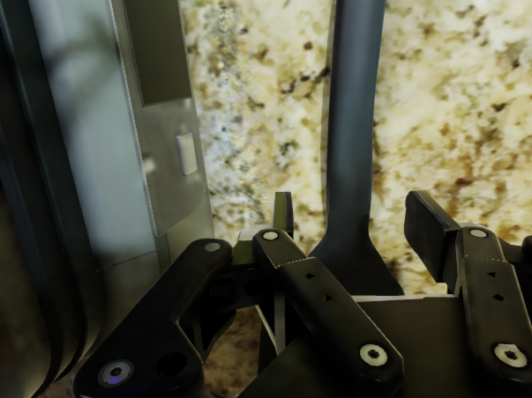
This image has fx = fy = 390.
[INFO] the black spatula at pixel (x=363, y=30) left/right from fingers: 1.0 cm to the right
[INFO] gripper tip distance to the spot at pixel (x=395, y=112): 7.1 cm
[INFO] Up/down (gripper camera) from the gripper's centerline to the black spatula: Up
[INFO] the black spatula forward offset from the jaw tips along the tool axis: 4.1 cm
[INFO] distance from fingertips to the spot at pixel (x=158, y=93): 9.6 cm
